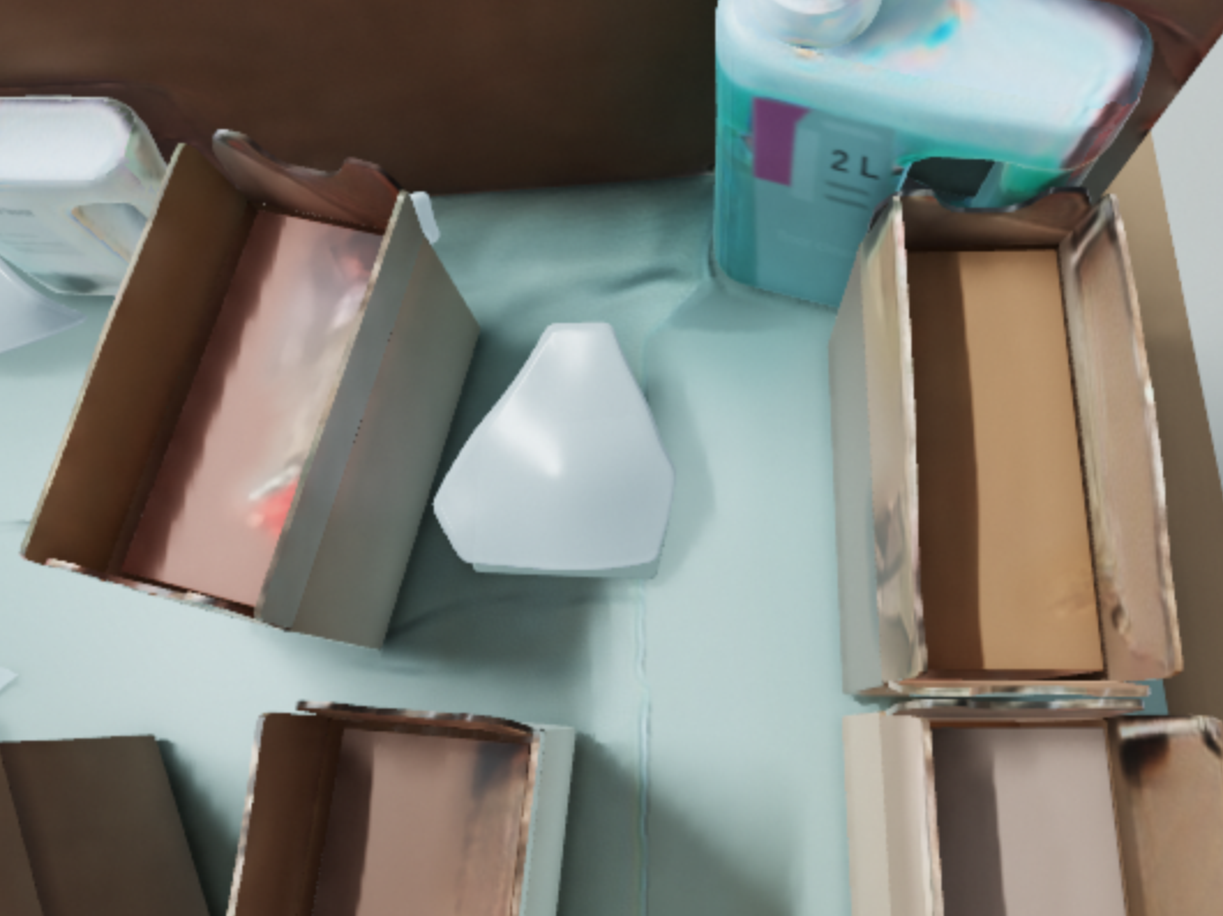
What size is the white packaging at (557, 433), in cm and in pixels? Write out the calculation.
Real size ≈ 14.6 cm
Endpoints: (551, 574), (562, 323)
Size in the image = √((562 - 551)² + (574 - 323)²) = 251 px
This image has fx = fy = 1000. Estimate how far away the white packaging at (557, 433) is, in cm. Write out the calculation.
Depth = focal length × real size / size in the image = 1000 × 14.6 / 251 = 58.2 cm
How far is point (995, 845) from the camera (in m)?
0.425
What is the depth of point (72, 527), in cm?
45.8
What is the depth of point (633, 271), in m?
0.660
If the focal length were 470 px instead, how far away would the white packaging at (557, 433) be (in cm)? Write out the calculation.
Depth = focal length × real size / size in the image = 470 × 14.6 / 251 = 27.3 cm
